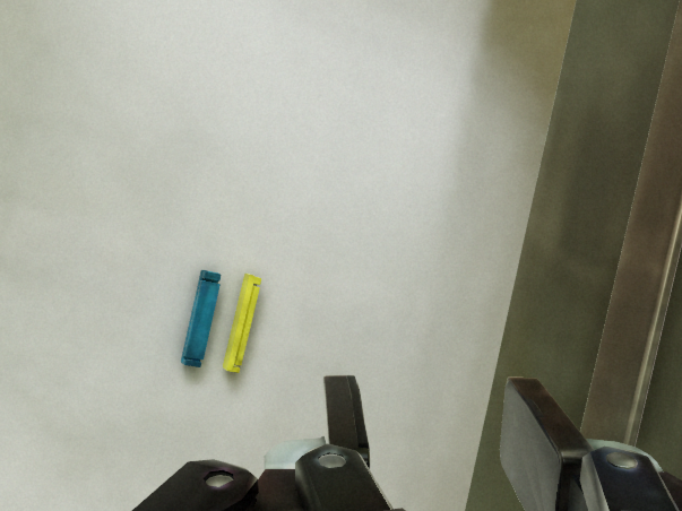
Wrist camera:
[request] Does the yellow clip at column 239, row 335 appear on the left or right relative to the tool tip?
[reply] left
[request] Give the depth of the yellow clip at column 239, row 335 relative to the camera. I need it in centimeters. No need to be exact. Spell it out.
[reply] forty-eight centimetres
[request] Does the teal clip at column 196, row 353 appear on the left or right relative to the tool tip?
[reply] left
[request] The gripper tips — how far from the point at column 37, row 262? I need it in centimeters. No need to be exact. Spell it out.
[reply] thirty-three centimetres
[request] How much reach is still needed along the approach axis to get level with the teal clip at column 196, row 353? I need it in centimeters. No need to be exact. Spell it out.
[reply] twenty-nine centimetres
